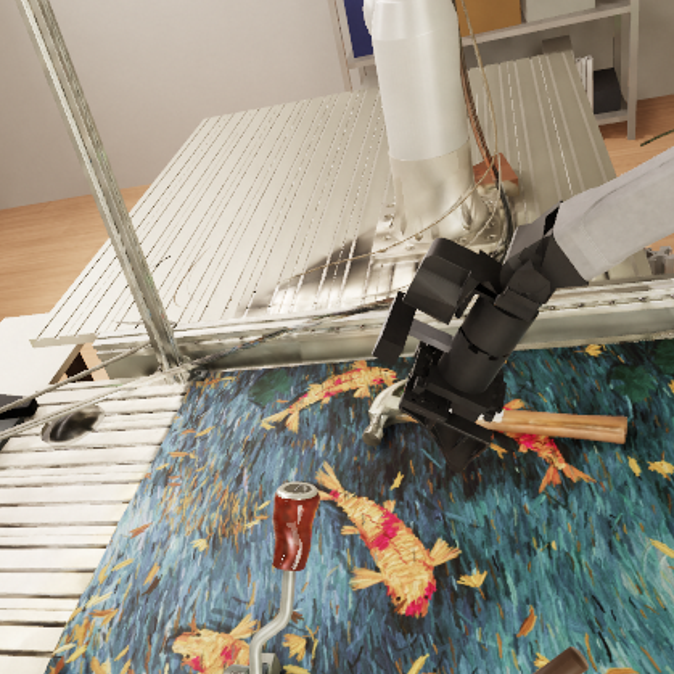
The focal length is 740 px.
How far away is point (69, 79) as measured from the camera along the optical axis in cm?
98.4

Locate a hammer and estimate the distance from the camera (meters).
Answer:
[518, 419], 0.965 meters

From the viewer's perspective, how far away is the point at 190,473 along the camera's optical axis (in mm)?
1037

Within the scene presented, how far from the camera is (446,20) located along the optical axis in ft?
3.684

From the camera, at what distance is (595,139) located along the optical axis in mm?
1533

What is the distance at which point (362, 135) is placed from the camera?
1844 millimetres

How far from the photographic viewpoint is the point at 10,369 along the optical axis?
1434 mm

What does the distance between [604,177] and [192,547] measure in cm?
98.5

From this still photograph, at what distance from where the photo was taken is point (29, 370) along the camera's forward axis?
1.413m

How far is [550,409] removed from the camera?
1000 mm

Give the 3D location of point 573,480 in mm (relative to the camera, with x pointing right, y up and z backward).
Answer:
(279, -170, -890)

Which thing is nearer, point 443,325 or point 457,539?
point 457,539

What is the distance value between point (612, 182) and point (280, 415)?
613mm

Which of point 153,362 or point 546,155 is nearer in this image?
point 153,362

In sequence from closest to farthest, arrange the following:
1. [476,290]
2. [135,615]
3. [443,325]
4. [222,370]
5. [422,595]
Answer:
[476,290], [422,595], [135,615], [443,325], [222,370]

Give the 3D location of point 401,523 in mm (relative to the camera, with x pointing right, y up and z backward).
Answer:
(77, -224, -885)

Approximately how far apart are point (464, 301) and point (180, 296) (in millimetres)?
740

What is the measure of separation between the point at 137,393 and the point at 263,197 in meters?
0.614
